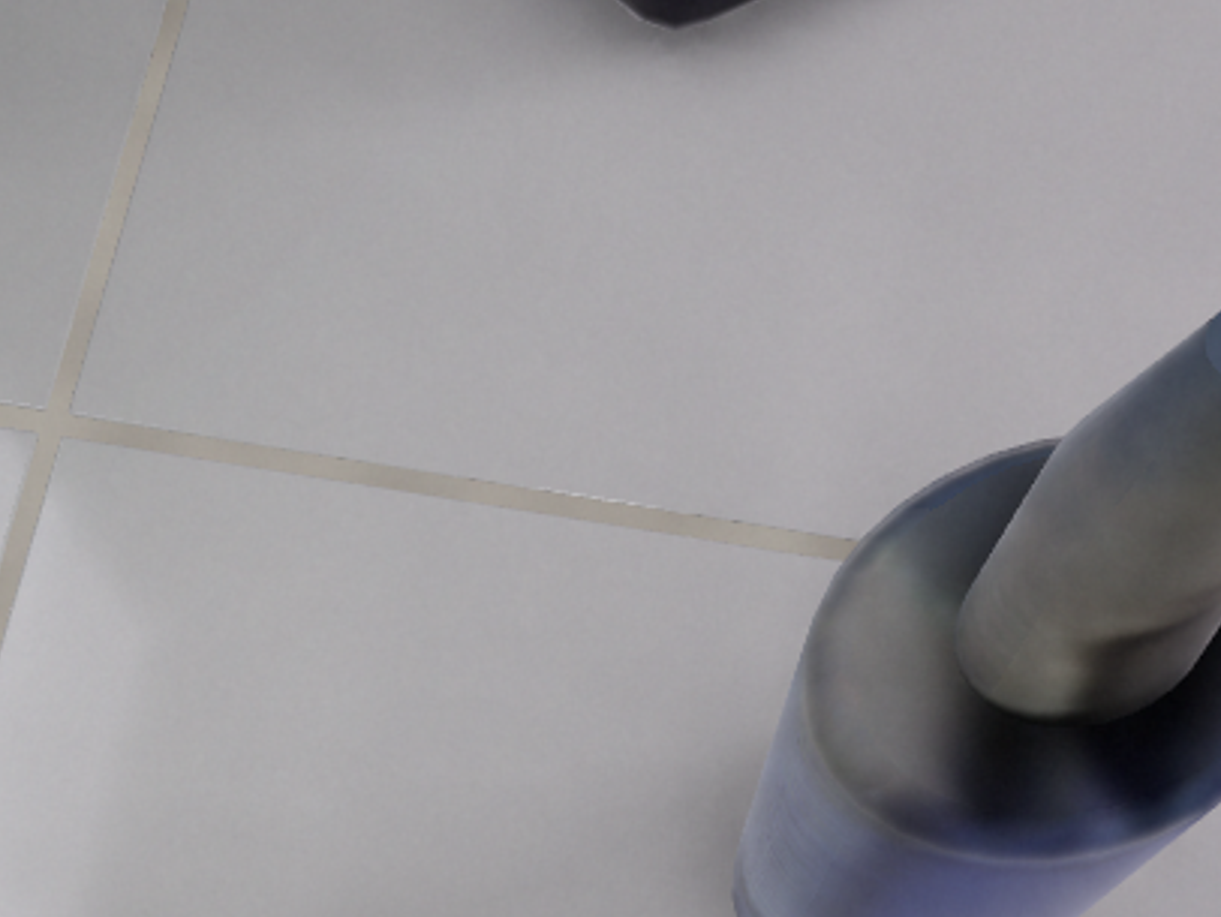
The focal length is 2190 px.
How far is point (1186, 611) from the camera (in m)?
0.170
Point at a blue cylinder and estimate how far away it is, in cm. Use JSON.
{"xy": [1195, 620], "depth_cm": 17.4}
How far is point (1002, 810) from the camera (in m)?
0.192
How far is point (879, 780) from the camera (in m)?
0.194
